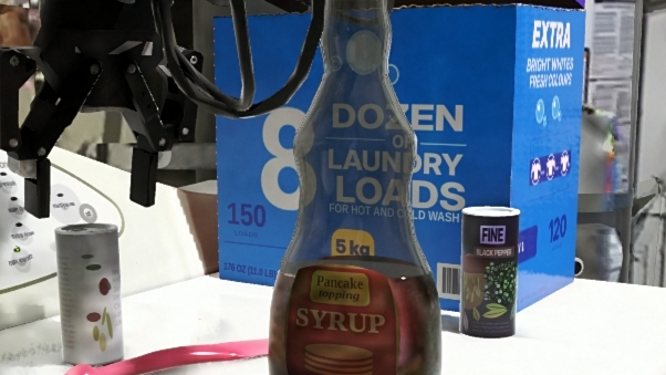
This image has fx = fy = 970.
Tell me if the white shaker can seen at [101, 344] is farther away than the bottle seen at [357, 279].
Yes.
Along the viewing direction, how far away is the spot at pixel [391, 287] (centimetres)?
About 51.2 cm from the camera.
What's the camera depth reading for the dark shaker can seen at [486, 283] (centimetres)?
Looks like 68.9 cm.
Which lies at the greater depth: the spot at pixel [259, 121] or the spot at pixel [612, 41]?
Farther: the spot at pixel [612, 41]
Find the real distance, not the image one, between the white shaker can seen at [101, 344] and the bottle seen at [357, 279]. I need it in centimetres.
Straight line: 20.3 cm.
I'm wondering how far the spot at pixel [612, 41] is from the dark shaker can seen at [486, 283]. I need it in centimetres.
Best guess: 117.8 cm.
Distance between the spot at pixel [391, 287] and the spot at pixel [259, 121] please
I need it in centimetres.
Close to 37.0 cm.
